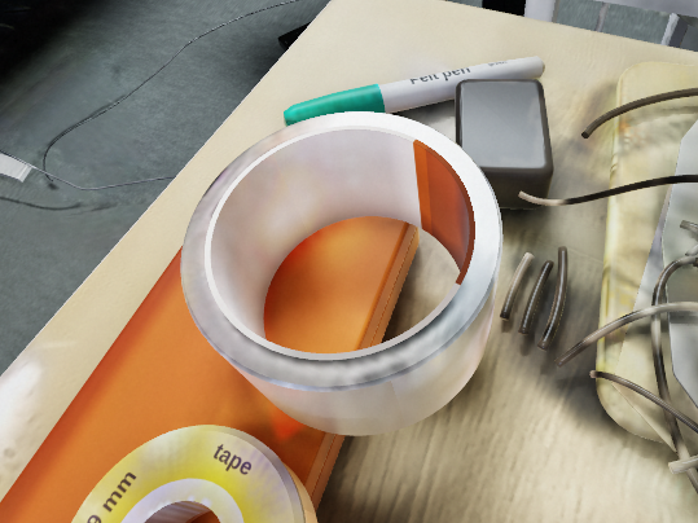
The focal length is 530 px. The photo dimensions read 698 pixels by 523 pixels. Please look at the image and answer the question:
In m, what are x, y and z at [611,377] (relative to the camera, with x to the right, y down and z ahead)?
(0.093, 0.041, 0.181)

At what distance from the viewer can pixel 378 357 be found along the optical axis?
0.426ft

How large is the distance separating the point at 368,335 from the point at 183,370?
6.7cm

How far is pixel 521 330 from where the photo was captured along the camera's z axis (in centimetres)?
19.9

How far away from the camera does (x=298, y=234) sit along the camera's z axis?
208 millimetres

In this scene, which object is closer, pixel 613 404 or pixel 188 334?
pixel 613 404

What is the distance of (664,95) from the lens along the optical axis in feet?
0.775

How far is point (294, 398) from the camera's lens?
13.9 cm

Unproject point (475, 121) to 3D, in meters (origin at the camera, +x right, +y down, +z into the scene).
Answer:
(0.057, -0.063, 0.233)

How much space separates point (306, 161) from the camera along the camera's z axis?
18.1 centimetres

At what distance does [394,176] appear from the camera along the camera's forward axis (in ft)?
0.613

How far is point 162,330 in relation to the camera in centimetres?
20.2

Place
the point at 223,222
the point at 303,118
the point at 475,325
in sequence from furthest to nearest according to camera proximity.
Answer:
1. the point at 303,118
2. the point at 223,222
3. the point at 475,325

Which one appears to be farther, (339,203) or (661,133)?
(661,133)

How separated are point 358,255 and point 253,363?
8.0 centimetres

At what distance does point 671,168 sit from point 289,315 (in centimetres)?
17.7

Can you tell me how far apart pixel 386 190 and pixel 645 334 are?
0.360 feet

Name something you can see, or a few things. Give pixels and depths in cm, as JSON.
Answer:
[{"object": "yellow tape roll", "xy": [134, 504], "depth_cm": 14.4}, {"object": "dark cable", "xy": [690, 91], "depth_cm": 23.5}]
